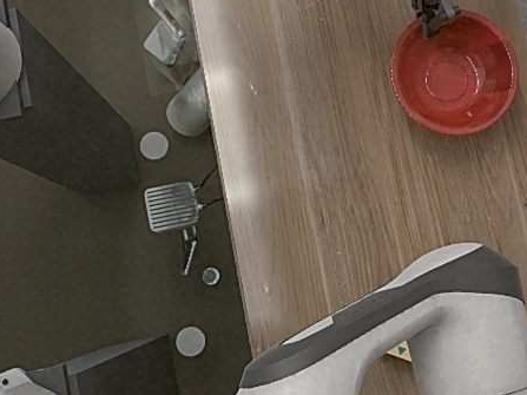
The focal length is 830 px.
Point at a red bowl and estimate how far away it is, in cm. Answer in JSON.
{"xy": [476, 51], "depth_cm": 110.0}
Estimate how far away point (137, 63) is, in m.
2.014
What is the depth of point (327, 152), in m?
1.131
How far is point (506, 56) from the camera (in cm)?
106.4
